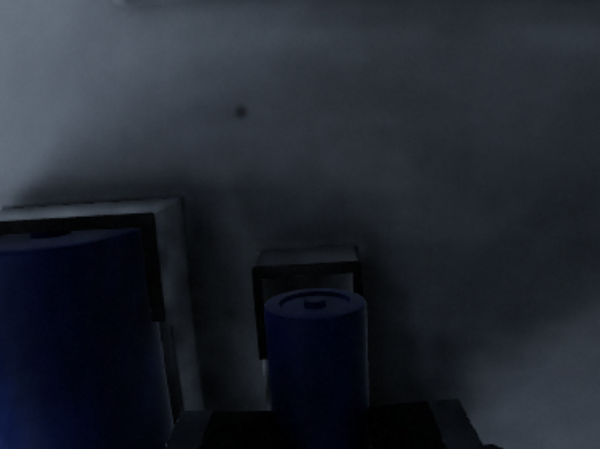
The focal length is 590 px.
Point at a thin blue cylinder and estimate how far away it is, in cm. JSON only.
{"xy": [301, 381], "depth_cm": 7.8}
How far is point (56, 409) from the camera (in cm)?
7.9
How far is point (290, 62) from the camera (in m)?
0.11
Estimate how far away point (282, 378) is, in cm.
8.0
